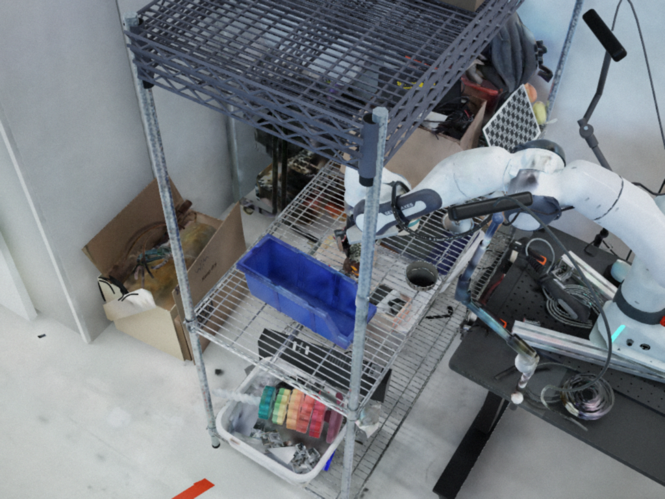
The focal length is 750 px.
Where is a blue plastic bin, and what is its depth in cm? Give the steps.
Pixel: (318, 300)
Opposite edges: (287, 315), (318, 260)
Span in the image = sqrt((318 - 287)**2 + (315 - 260)**2) = 63 px
Physical span ~ 17.2 cm
Depth = focal length * physical span / span in the image = 750 * 17.2 / 63 = 204.8 cm
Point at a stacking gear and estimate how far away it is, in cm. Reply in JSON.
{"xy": [306, 415], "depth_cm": 223.4}
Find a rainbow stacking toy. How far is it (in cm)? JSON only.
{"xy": [330, 416], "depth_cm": 223.1}
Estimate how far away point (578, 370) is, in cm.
188.7
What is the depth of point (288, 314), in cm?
201.5
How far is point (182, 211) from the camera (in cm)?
277.9
